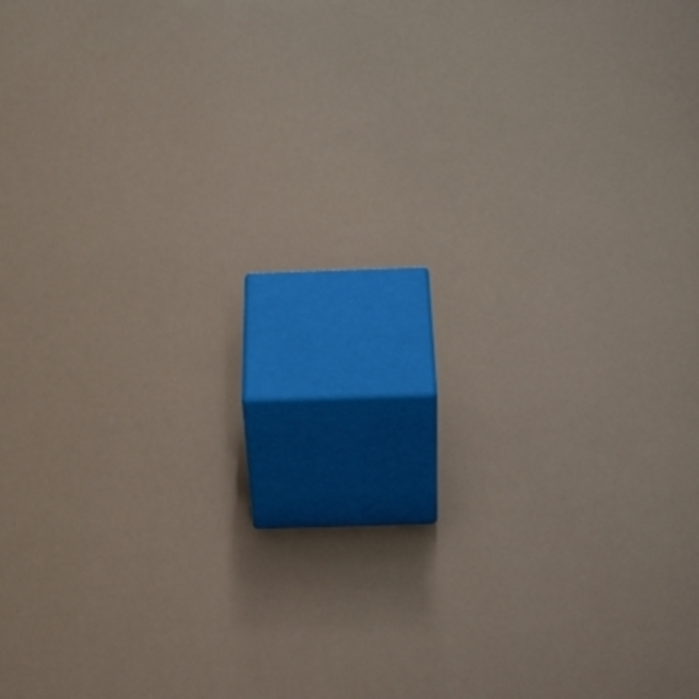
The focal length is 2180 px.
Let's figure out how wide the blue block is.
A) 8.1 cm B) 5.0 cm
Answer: B
